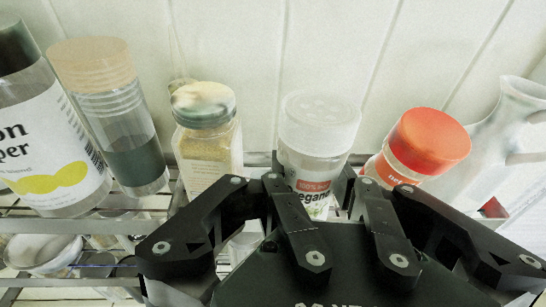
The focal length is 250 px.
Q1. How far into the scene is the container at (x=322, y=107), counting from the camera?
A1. 131 mm

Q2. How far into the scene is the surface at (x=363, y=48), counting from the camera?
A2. 202 mm

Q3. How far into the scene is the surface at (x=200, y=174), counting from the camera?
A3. 191 mm

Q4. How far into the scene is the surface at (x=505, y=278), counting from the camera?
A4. 77 mm

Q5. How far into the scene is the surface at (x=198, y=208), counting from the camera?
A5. 96 mm

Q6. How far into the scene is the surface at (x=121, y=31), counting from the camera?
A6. 188 mm

